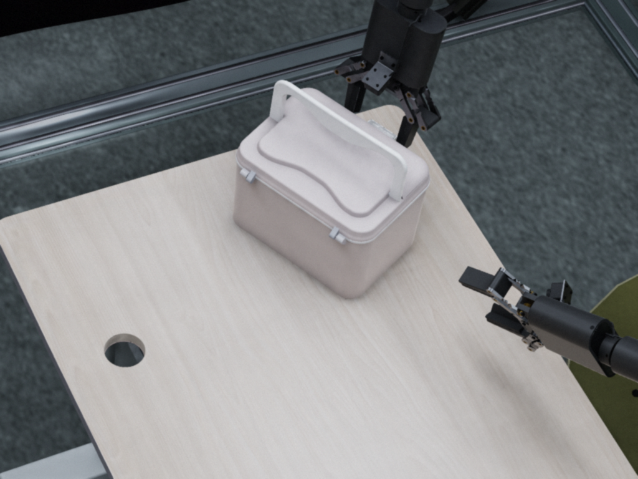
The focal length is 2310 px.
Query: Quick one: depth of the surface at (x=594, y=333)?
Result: about 271 cm
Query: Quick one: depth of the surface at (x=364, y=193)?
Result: about 288 cm
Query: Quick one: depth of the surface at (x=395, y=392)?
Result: about 288 cm
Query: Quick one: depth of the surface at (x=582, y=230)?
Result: about 390 cm
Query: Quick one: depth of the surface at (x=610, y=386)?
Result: about 326 cm
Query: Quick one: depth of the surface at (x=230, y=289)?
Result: about 296 cm
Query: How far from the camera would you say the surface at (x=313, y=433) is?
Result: about 283 cm
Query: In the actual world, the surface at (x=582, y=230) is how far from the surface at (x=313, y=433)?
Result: about 118 cm
